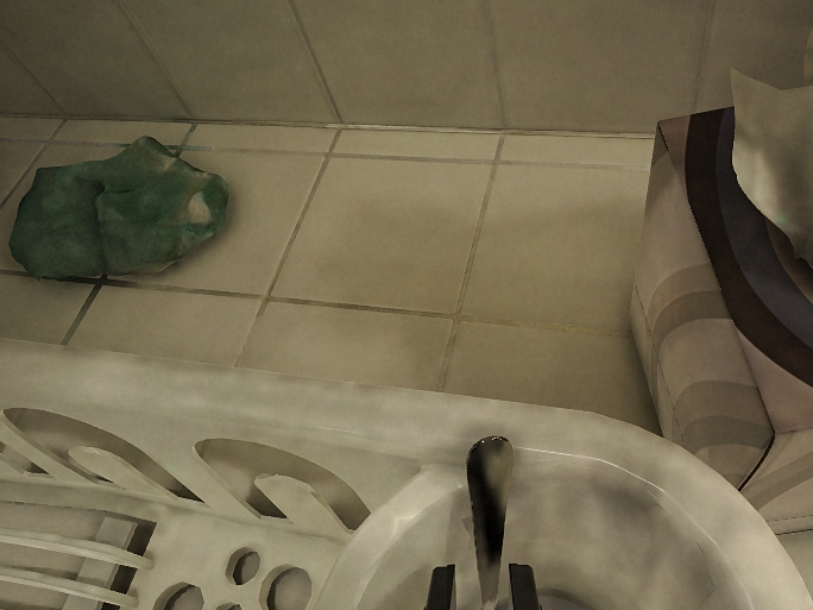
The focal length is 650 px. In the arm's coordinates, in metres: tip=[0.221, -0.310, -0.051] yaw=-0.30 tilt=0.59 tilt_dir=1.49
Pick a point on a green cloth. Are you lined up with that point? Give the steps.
Green cloth: at (127, 222)
Where the gripper would land: (489, 608)
Gap right in the picture: about -0.221 m
Gap up in the picture: about 0.217 m
Picture right, in the arm's axes = (cos(yaw), sin(yaw)) = (cos(-0.30), sin(-0.30)) = (0.955, -0.296)
Picture up, in the arm's axes = (-sin(yaw), cos(yaw)) = (0.296, 0.955)
Move = gap right * picture right + gap up * picture up = -0.221 * (0.955, -0.296) + 0.217 * (0.296, 0.955) = (-0.147, 0.273) m
Goal = tip + move = (0.221, -0.310) + (-0.147, 0.273) = (0.074, -0.037) m
Length of the move = sqrt((-0.147)^2 + 0.273^2) = 0.310 m
Lined up (within 0.02 m)? 0.310 >= 0.02, so no
